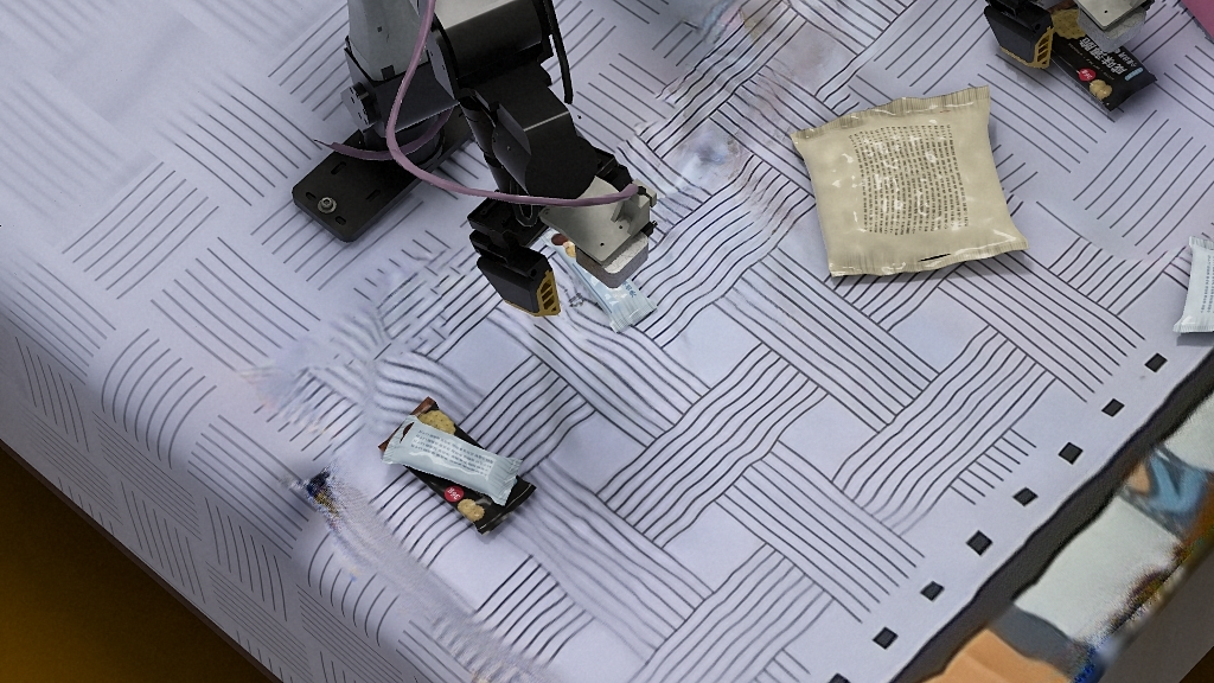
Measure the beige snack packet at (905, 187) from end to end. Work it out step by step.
Physical span: about 14.9 cm
Endpoints: (817, 210), (994, 165)
Span in the image = sqrt((994 - 817)^2 + (210 - 165)^2) = 183 px
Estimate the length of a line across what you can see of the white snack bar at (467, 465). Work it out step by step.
Physical span: about 10.3 cm
Endpoints: (392, 436), (513, 483)
Span in the image = sqrt((513 - 392)^2 + (483 - 436)^2) = 130 px
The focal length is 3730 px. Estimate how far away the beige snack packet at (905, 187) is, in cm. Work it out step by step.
Depth = focal length * physical span / span in the image = 3730 * 14.9 / 183 = 303.7 cm
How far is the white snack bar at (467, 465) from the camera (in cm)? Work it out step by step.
Depth = focal length * physical span / span in the image = 3730 * 10.3 / 130 = 295.5 cm
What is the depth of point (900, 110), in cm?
306.0
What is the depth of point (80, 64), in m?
3.134
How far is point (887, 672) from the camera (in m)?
2.823
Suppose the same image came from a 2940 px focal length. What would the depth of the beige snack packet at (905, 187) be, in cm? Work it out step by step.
Depth = focal length * physical span / span in the image = 2940 * 14.9 / 183 = 239.4 cm
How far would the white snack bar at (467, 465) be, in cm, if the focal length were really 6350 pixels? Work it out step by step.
Depth = focal length * physical span / span in the image = 6350 * 10.3 / 130 = 503.1 cm
